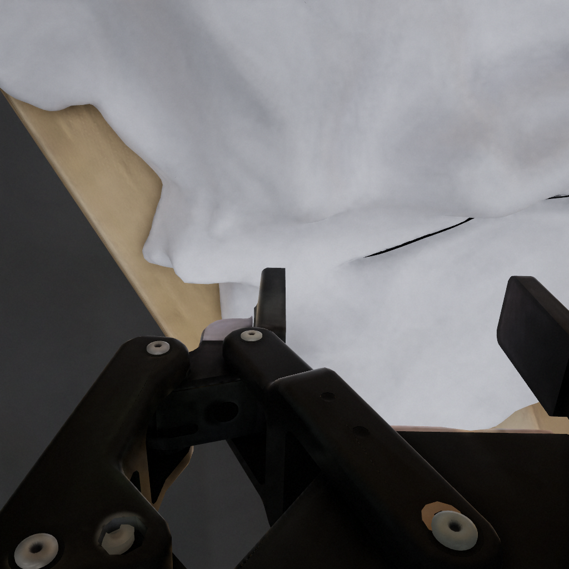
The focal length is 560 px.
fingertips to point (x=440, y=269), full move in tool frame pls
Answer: right 56 millimeters / down 51 millimeters / forward 137 millimeters
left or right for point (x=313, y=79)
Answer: left
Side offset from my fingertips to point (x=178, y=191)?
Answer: left 88 millimeters
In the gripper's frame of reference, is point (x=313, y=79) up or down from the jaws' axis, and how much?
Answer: up 55 millimeters
